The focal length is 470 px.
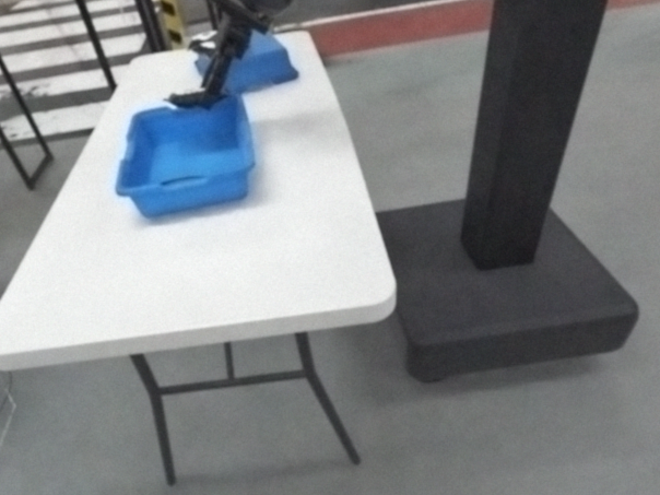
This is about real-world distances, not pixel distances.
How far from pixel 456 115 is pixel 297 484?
2065 mm

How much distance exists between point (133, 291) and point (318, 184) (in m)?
0.364

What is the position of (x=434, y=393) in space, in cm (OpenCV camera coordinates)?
(28.2, 41.1, 138.2)

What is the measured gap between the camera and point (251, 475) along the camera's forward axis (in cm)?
122.5

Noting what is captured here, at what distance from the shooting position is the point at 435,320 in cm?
125.7

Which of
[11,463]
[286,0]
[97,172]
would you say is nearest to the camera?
[286,0]

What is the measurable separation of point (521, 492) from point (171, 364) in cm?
103.1

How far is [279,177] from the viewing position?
0.865 metres

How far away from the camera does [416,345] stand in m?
1.223

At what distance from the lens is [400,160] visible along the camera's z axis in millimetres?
2311

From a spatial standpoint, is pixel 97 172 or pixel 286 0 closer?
pixel 286 0

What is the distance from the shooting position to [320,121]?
101.8 centimetres

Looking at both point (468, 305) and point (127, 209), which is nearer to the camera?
point (127, 209)

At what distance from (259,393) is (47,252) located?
82.4 centimetres

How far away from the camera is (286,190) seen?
83.1cm

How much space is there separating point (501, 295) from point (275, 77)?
2.709ft

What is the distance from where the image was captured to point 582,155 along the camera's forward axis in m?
2.230

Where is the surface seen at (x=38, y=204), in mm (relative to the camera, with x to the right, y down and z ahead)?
(-1494, -218, 2237)

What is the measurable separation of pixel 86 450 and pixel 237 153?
98.1cm

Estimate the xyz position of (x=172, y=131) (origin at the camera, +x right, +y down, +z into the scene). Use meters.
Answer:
(-0.349, -0.253, 0.980)

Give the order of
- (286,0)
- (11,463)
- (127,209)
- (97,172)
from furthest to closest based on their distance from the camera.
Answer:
1. (11,463)
2. (97,172)
3. (127,209)
4. (286,0)

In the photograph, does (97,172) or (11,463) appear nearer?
(97,172)

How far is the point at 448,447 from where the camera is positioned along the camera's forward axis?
49.94 inches
